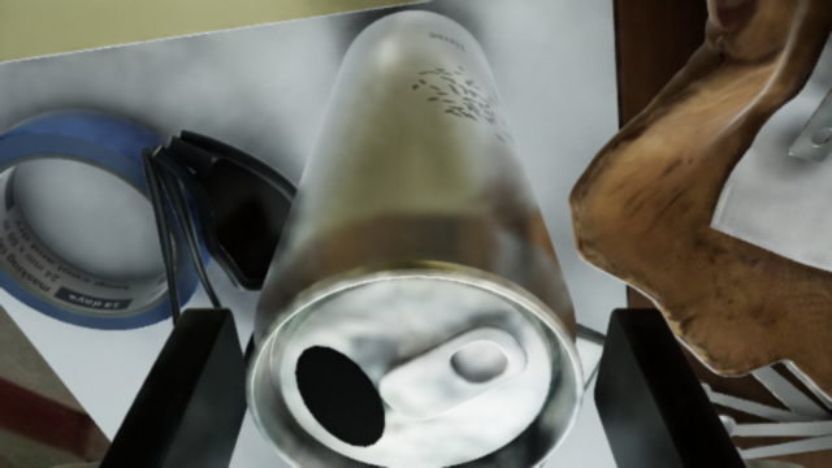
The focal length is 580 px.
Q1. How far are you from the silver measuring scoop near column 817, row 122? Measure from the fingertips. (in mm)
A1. 162

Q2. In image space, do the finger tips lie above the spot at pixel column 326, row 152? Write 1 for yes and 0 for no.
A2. 0

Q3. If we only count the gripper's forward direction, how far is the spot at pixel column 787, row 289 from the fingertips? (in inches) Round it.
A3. 4

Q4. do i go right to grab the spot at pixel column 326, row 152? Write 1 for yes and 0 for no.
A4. 0

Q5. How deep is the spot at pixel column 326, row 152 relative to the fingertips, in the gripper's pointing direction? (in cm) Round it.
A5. 3

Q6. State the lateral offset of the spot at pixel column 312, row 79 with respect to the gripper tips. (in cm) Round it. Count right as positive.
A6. -4

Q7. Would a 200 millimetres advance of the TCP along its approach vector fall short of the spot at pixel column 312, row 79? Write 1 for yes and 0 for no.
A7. 0

